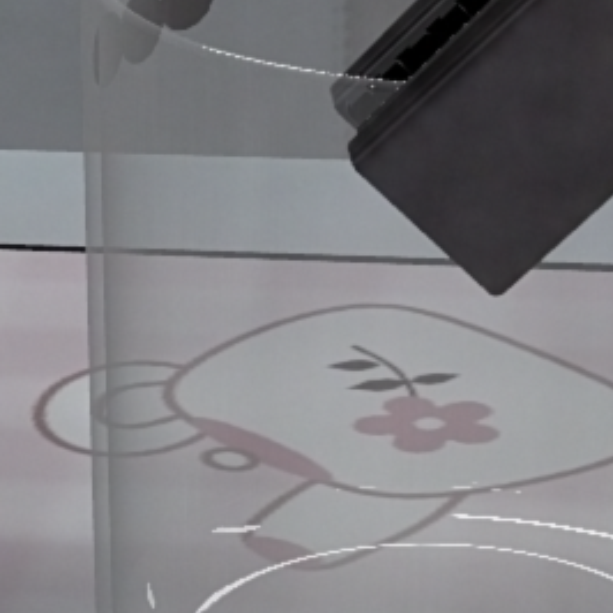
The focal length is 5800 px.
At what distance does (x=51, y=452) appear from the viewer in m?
0.864

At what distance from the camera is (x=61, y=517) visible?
842mm

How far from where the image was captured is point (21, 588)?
818 mm

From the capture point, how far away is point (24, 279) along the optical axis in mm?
931

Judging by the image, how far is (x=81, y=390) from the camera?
2.909 feet

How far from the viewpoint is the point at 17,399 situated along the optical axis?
883 millimetres

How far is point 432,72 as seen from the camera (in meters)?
0.566

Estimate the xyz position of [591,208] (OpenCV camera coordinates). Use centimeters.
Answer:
(2.8, -1.0, 57.1)

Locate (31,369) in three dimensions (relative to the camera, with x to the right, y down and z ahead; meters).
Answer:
(-0.042, 0.010, 0.895)

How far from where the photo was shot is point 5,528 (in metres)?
0.838

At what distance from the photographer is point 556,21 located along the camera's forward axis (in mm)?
562

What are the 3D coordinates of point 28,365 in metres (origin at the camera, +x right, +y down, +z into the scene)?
(-0.043, 0.009, 0.896)
